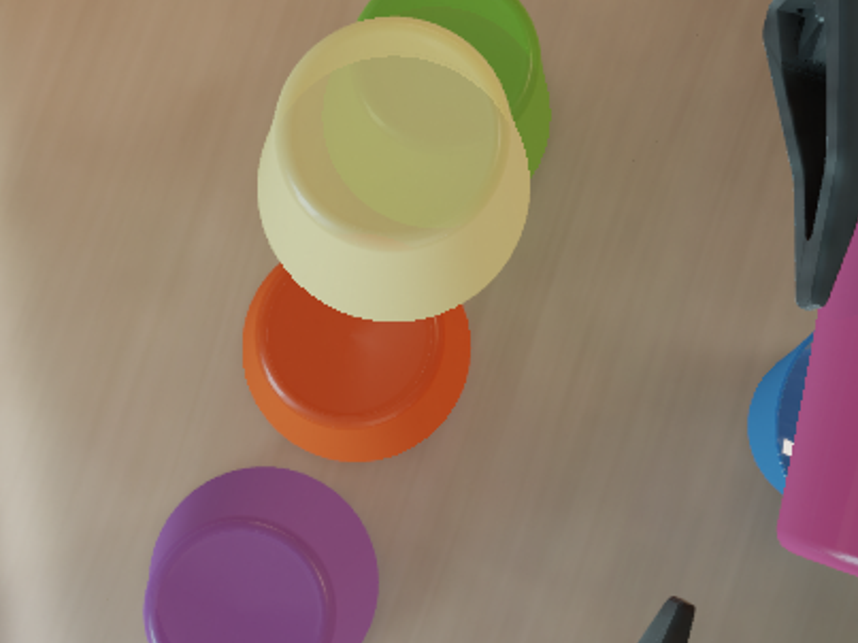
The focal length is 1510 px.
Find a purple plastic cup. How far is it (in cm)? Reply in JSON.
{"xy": [303, 567], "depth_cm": 43.3}
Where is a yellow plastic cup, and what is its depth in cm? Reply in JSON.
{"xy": [350, 173], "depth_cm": 35.3}
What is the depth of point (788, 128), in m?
0.361
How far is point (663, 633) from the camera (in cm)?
33.0
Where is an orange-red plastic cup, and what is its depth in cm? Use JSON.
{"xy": [314, 377], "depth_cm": 43.6}
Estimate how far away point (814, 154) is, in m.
0.354
